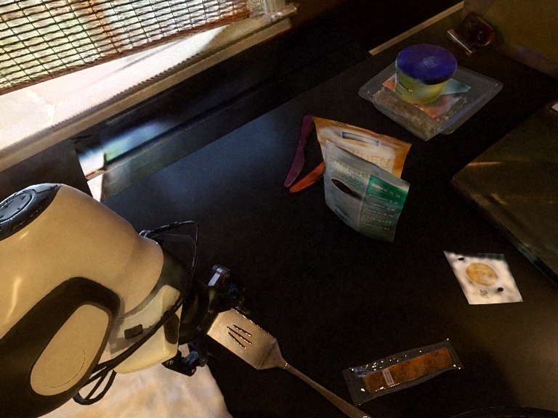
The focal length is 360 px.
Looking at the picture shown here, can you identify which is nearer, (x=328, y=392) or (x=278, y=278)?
(x=328, y=392)

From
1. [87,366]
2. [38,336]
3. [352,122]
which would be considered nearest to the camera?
[38,336]

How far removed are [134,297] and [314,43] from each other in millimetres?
1178

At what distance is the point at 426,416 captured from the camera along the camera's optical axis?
0.494m

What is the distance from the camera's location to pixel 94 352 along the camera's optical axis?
0.290 m

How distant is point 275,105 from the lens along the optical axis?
3.818 ft

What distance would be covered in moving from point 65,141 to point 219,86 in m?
0.551

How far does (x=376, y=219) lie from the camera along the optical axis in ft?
1.791

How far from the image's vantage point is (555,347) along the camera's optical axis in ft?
1.682

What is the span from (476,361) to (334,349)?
20.3 centimetres

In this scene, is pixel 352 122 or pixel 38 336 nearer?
pixel 38 336

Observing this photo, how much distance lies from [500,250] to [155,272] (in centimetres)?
53.4

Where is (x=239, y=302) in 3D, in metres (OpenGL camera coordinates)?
(-0.057, -0.134, -0.510)

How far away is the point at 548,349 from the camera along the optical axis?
513mm

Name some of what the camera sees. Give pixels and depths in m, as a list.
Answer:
- green tub [424,64]: 0.608 m
- green grey pouch [362,206]: 0.533 m
- brown wrapped snack bar [370,382]: 0.501 m
- clear plastic food container [460,91]: 0.651 m
- small white packet [479,278]: 0.562 m
- dark red clamp [468,30]: 0.751 m

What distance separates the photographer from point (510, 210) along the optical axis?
58.3cm

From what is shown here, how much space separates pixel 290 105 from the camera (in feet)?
2.500

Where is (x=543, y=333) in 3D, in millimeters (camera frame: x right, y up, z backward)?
(387, -183, -522)
